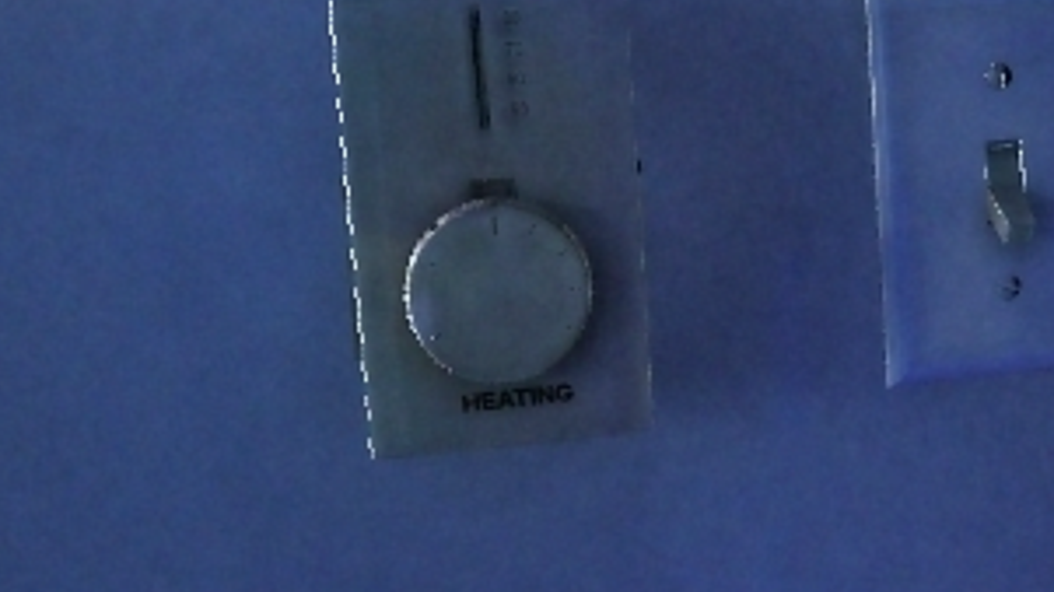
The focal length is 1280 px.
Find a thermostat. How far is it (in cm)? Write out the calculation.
Pixel: (551, 134)
Endpoints: (343, 229), (643, 204)
Span in the image = sqrt((643 - 343)^2 + (229 - 204)^2) = 301 px
Physical span ≈ 7.2 cm
Distance from the camera = focal length * physical span / span in the image = 1280 * 7.2 / 301 = 30.6 cm
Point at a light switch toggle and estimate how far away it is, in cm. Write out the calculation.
Pixel: (1010, 190)
Endpoints: (993, 147), (1018, 245)
Span in the image = sqrt((1018 - 993)^2 + (245 - 147)^2) = 101 px
Physical span ≈ 2.8 cm
Distance from the camera = focal length * physical span / span in the image = 1280 * 2.8 / 101 = 35.5 cm
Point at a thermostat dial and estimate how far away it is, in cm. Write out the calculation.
Pixel: (512, 310)
Endpoints: (406, 290), (591, 290)
Span in the image = 591 - 406 = 185 px
Physical span ≈ 4.3 cm
Distance from the camera = focal length * physical span / span in the image = 1280 * 4.3 / 185 = 29.8 cm
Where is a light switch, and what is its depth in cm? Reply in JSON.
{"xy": [1027, 313], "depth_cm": 36.4}
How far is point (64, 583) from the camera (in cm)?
34.4
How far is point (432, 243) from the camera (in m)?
0.298
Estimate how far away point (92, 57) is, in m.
0.331
